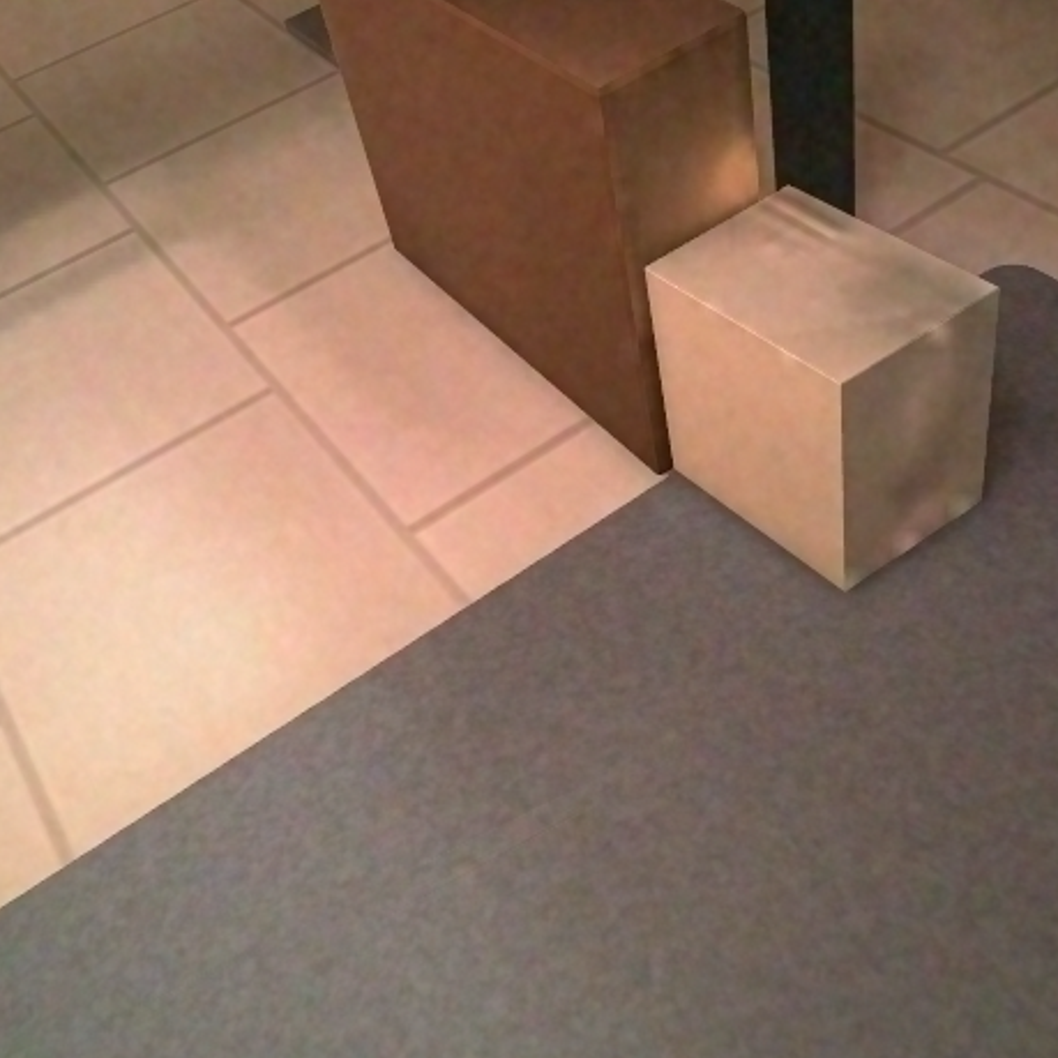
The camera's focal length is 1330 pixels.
Edge to edge, how wide is the small carton at pixel x=851, y=420? (Unit: centimeters) Just the number. 26.8
